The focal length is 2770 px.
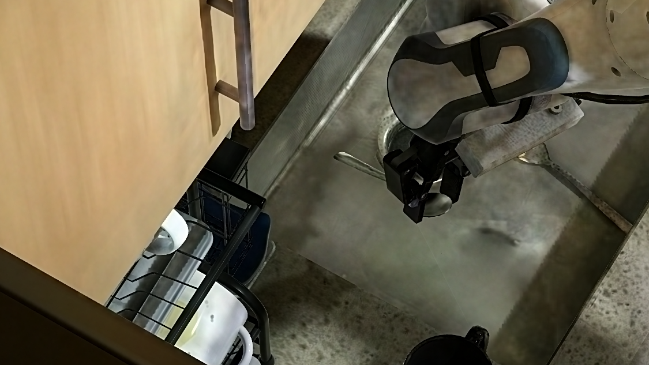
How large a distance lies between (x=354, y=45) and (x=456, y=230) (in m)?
0.237

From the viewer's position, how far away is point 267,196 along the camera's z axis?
9.975 ft

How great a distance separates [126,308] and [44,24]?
2.526ft

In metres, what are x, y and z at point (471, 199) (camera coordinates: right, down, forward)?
(0.161, 0.019, 3.040)

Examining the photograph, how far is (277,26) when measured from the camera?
7.261 ft

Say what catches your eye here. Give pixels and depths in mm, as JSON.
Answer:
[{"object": "spoon", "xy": [536, 152], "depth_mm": 3058}]

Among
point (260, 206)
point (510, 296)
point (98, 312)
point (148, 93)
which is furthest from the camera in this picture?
point (510, 296)

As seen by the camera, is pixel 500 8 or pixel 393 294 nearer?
pixel 500 8

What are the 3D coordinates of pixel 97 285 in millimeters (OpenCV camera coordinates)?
(-174, 79, 2123)

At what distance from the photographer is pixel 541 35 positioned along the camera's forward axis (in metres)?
2.309

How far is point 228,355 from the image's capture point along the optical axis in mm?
2716

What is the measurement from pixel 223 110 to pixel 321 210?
0.849 m

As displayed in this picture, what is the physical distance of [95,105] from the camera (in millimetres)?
1935

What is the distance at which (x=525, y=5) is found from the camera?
249.5 centimetres

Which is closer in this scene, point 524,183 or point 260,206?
point 260,206

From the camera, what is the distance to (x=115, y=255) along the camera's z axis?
2.128 m

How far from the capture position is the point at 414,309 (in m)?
2.976

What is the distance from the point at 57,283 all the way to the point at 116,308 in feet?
3.984
